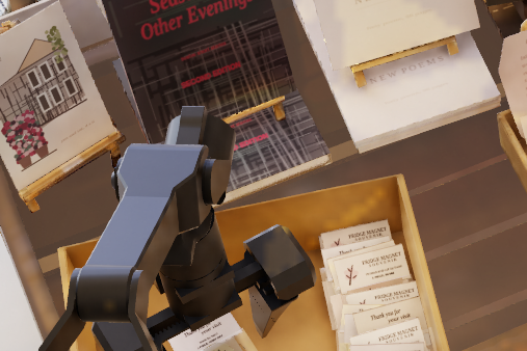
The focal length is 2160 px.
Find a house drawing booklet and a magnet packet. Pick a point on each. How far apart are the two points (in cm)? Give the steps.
House drawing booklet: pixel (44, 128), depth ≈ 197.6 cm
Magnet packet: pixel (343, 237), depth ≈ 192.7 cm
Difference in the image plane ≈ 29.1 cm
Depth difference = 197.6 − 192.7 = 4.9 cm
Total distance = √(difference in the image plane² + depth difference²) = √(29.1² + 4.9²) = 29.5 cm
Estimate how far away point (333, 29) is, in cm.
198.9
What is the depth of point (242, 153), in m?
2.008
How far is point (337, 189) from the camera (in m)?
1.892
